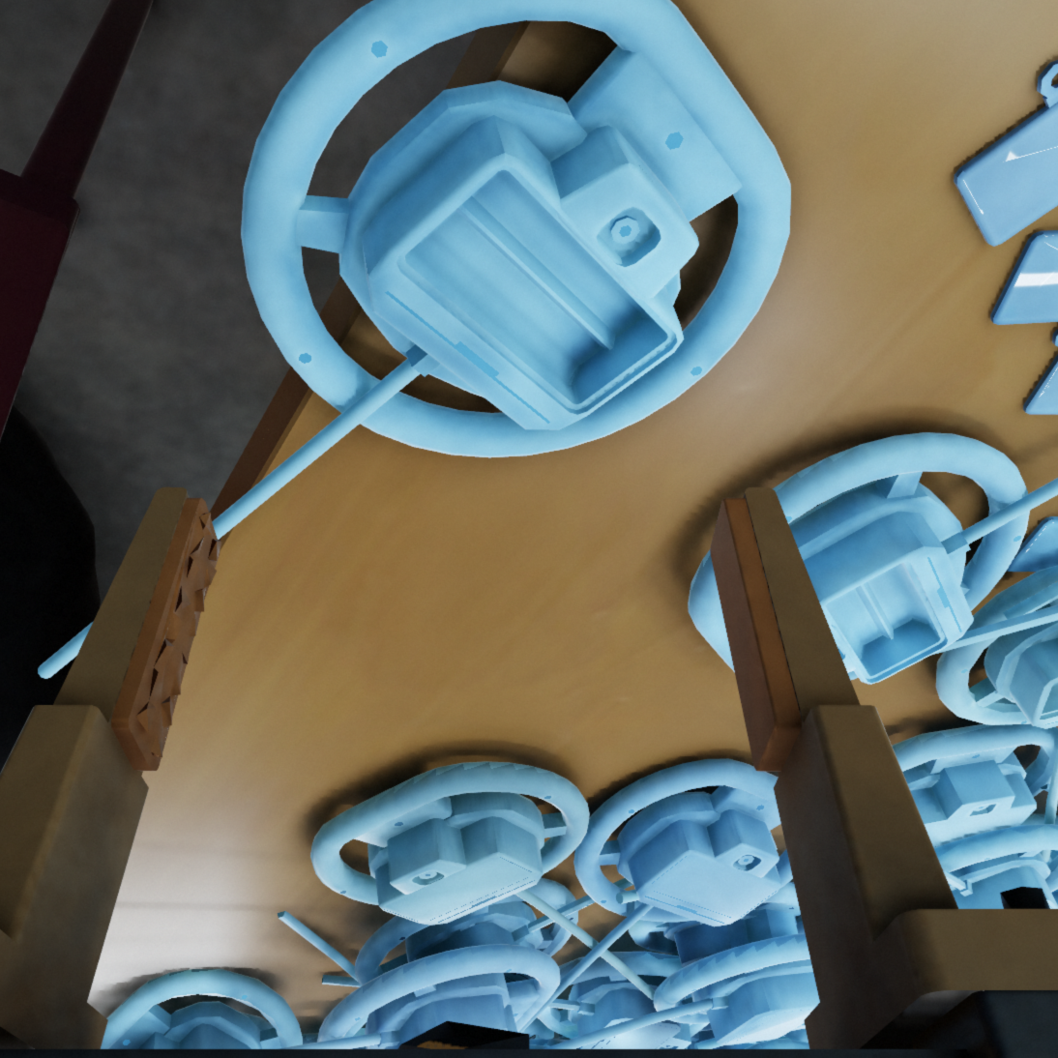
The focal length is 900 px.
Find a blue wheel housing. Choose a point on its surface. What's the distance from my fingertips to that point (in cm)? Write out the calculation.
Where the fingertips would meet: pixel (467, 522), depth ≈ 13.0 cm
Blue wheel housing: pixel (453, 244), depth ≈ 16.2 cm
Ahead = object depth − fingertip depth = 16.2 − 13.0 = 3.2 cm
Right of the fingertips ≈ -0.4 cm
Down from the fingertips ≈ -4.7 cm
Straight-line distance = √(ahead² + right² + down²) = √(3.2² + (-0.4)² + (-4.7)²) = 5.7 cm
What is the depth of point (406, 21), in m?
0.138
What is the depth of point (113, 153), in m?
0.911
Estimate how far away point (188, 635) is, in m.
0.120
